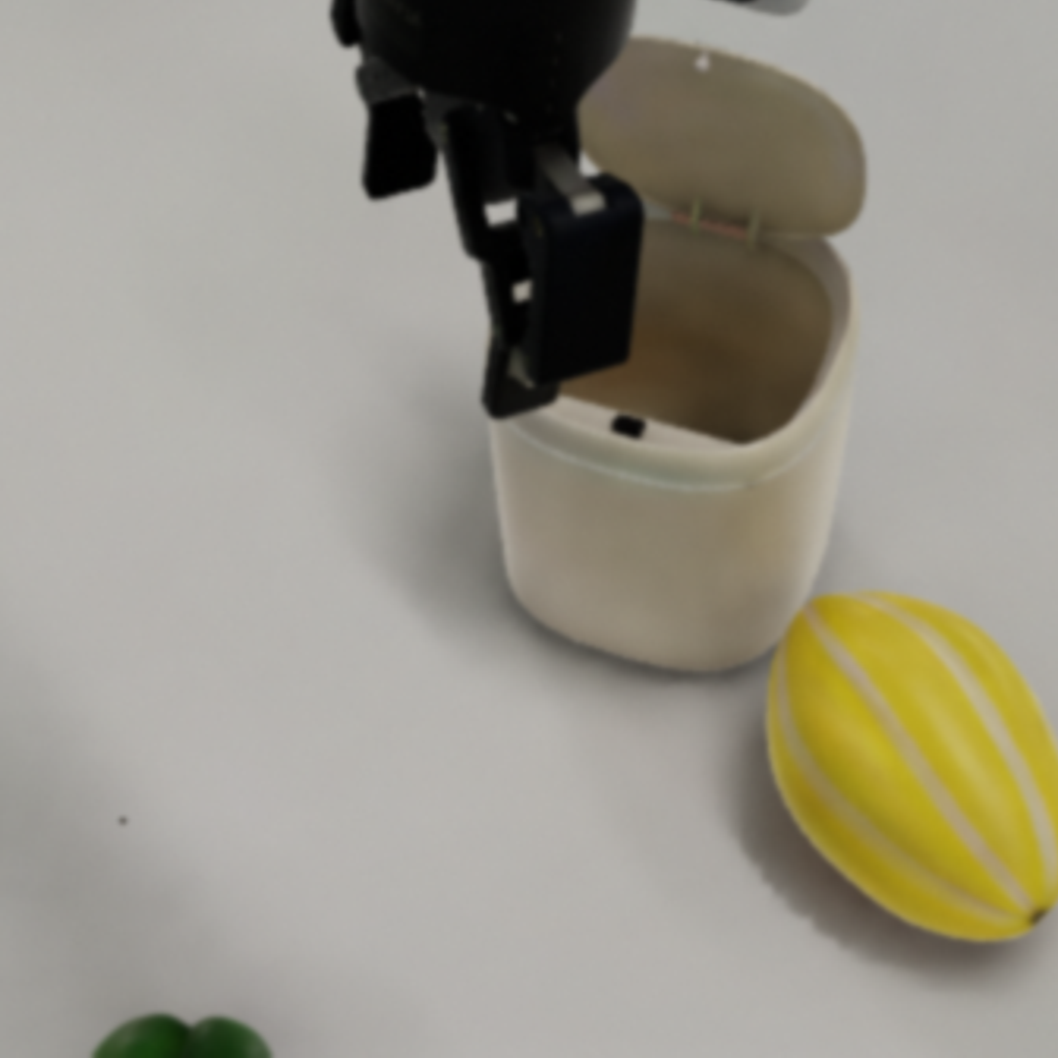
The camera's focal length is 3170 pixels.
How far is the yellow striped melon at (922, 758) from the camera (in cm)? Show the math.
Actual size ~ 11.7 cm
Endpoints: (922, 598), (922, 924)
Size in pixels = 924 - 598 = 326 px
Depth = focal length * actual size / size in pixels = 3170 * 11.7 / 326 = 113.8 cm
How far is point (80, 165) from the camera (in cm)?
146.0
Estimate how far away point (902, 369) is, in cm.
133.5
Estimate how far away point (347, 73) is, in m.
1.486
